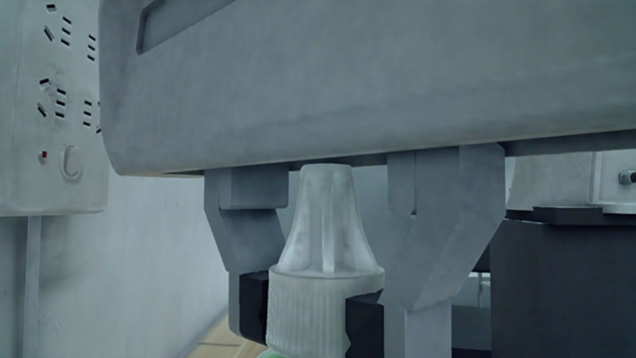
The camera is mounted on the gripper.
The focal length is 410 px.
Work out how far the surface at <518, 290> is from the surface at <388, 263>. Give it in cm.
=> Approx. 55.2 cm.
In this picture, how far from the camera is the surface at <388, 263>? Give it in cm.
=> Approx. 102.5 cm.
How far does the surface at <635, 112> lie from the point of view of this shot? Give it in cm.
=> Approx. 4.6 cm.
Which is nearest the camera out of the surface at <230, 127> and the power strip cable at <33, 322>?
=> The surface at <230, 127>.
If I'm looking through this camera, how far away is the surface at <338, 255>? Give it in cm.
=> Approx. 9.4 cm.
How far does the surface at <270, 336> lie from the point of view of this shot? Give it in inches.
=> Approx. 3.6 in.
